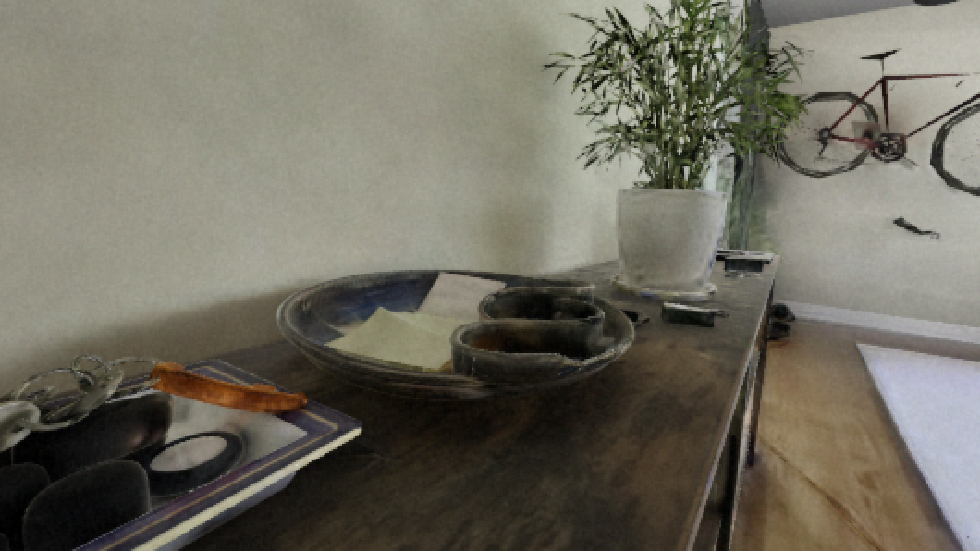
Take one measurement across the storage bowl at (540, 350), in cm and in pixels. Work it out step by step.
Real size ~ 24.2 cm
Opposite edges: (285, 335), (633, 335)
Apparent size = 633 - 285 = 348 px
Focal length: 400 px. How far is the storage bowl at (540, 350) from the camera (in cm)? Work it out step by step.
Depth = focal length * real size / apparent size = 400 * 24.2 / 348 = 27.8 cm
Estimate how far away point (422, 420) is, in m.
0.238
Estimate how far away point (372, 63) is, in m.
0.422
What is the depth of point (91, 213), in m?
0.263
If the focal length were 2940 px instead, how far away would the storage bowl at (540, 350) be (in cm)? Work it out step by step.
Depth = focal length * real size / apparent size = 2940 * 24.2 / 348 = 204.4 cm
